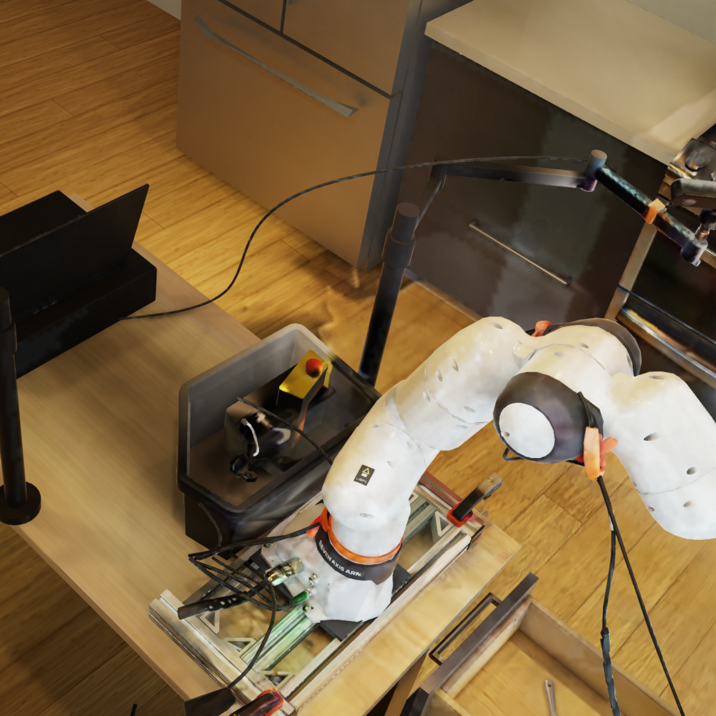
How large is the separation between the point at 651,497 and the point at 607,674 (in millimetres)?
196

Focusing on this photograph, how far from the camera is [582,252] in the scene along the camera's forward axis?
112.84 inches

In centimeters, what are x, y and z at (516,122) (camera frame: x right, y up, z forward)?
(41.9, 62.5, 280.0)

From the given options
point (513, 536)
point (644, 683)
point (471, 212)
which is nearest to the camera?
point (644, 683)

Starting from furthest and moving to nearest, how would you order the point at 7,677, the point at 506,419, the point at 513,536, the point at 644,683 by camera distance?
the point at 513,536
the point at 644,683
the point at 7,677
the point at 506,419

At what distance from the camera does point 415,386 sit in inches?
51.15

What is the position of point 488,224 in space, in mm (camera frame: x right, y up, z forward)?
(375, 383, 3033)

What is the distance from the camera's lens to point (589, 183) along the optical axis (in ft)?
6.006

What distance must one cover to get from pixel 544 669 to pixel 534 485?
3.671 feet

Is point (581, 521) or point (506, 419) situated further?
point (581, 521)

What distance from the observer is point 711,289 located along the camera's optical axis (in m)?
2.584

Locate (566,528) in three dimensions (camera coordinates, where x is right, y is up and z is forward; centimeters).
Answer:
(56.1, -45.9, 283.6)

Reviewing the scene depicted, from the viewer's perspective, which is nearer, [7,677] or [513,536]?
[7,677]

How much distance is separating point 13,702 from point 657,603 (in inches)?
62.00

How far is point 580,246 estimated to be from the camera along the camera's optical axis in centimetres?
286.2

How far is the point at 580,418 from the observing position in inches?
43.94

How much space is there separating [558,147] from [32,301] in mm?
1485

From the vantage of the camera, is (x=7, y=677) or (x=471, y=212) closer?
(x=7, y=677)

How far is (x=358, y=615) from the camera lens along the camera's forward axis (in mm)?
1624

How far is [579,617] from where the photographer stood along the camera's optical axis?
264.4 cm

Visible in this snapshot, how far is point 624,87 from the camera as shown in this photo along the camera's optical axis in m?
2.725

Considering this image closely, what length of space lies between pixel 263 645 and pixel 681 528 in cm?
64.5

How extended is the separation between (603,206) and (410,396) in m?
1.616
